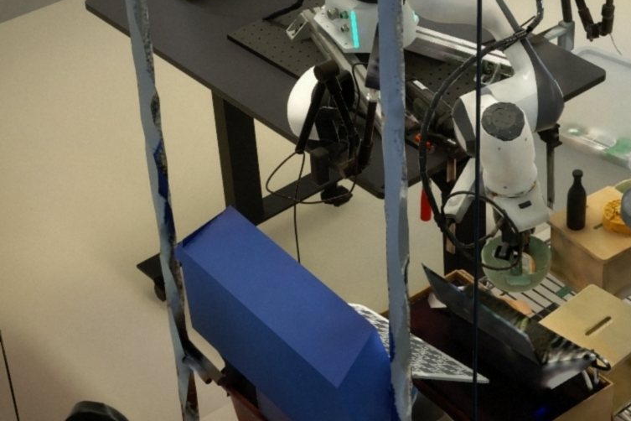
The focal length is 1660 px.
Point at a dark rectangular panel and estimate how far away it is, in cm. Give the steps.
Location: (540, 350)
Endpoints: (507, 375), (537, 322)
Size in pixels = sqrt((537 - 507)**2 + (375 - 322)**2) = 61 px
Real size ~ 8.6 cm
Distance from the camera = focal length * real size / size in pixels = 1660 * 8.6 / 61 = 234.0 cm
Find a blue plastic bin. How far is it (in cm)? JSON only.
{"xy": [272, 311], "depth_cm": 202.5}
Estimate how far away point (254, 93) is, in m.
3.27
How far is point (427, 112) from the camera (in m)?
2.64
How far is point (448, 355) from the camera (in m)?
2.39
